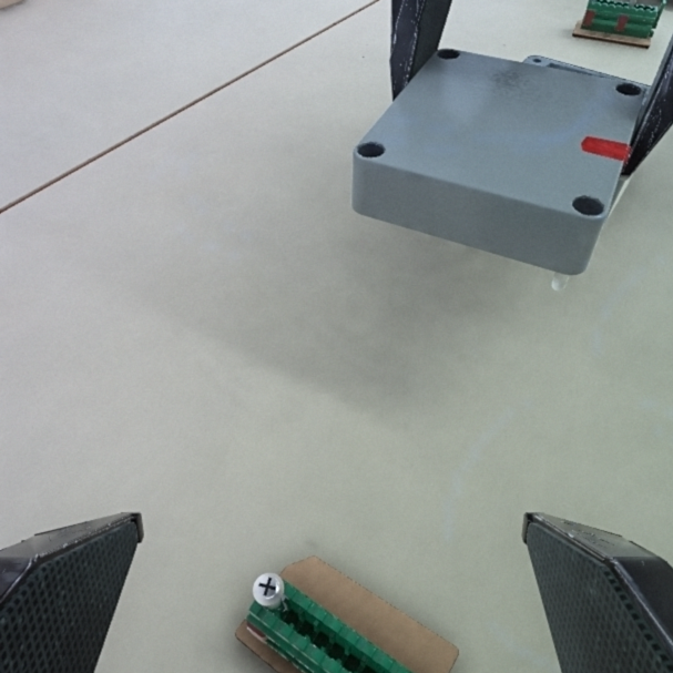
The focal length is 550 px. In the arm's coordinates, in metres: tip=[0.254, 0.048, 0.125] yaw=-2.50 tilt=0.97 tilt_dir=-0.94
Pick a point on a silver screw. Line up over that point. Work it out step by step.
Silver screw: at (272, 587)
Spot straight below the gripper: (336, 612)
Error right in the image ≈ -0.015 m
Error up in the image ≈ -0.001 m
Image right, in the arm's axes = (cos(yaw), sin(yaw)) = (cos(-2.50), sin(-2.50)) = (-0.801, -0.598)
Image up, in the arm's axes = (-sin(yaw), cos(yaw)) = (0.598, -0.801)
Move = error right × image right + error up × image up = -0.015 × (-0.801, -0.598) + (-0.001) × (0.598, -0.801) = (0.011, 0.010) m
New position = tip + move = (0.254, 0.048) + (0.011, 0.010) = (0.265, 0.058) m
Length of the move = √(0.011² + 0.010²) = 0.015 m
Lined up before the move (within 0.02 m)? 0.015 < 0.02, so yes
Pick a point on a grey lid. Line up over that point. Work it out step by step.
Grey lid: at (431, 155)
Spot straight below the gripper: (336, 612)
Error right in the image ≈ 0.026 m
Error up in the image ≈ 0.107 m
Image right, in the arm's axes = (cos(yaw), sin(yaw)) = (cos(-2.50), sin(-2.50)) = (-0.801, -0.598)
Image up, in the arm's axes = (-sin(yaw), cos(yaw)) = (0.598, -0.801)
Move = error right × image right + error up × image up = 0.026 × (-0.801, -0.598) + 0.107 × (0.598, -0.801) = (0.043, -0.101) m
New position = tip + move = (0.254, 0.048) + (0.043, -0.101) = (0.297, -0.053) m
Length of the move = √(0.043² + (-0.101)²) = 0.110 m
Lined up before the move (within 0.02 m)? 0.110 ≥ 0.02, so no
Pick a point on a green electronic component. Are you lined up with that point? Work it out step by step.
Green electronic component: at (613, 22)
Spot straight below the gripper: (336, 612)
Error right in the image ≈ 0.186 m
Error up in the image ≈ 0.381 m
Image right, in the arm's axes = (cos(yaw), sin(yaw)) = (cos(-2.50), sin(-2.50)) = (-0.801, -0.598)
Image up, in the arm's axes = (-sin(yaw), cos(yaw)) = (0.598, -0.801)
Move = error right × image right + error up × image up = 0.186 × (-0.801, -0.598) + 0.381 × (0.598, -0.801) = (0.079, -0.416) m
New position = tip + move = (0.254, 0.048) + (0.079, -0.416) = (0.333, -0.368) m
Length of the move = √(0.079² + (-0.416)²) = 0.423 m
Lined up (within 0.02 m)? 0.423 ≥ 0.02, so no
